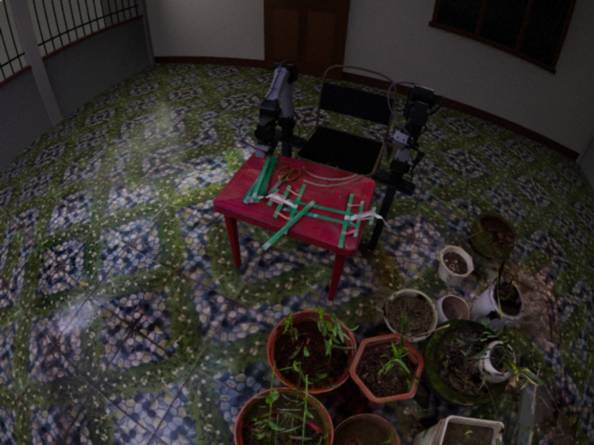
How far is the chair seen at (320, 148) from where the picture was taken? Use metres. 1.82 m.
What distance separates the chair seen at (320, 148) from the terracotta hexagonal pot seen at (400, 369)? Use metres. 1.33 m.
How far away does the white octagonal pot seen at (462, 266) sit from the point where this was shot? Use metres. 1.53 m.
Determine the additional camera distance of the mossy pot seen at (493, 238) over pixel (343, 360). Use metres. 0.50 m.
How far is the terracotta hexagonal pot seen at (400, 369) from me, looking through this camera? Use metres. 1.03 m.
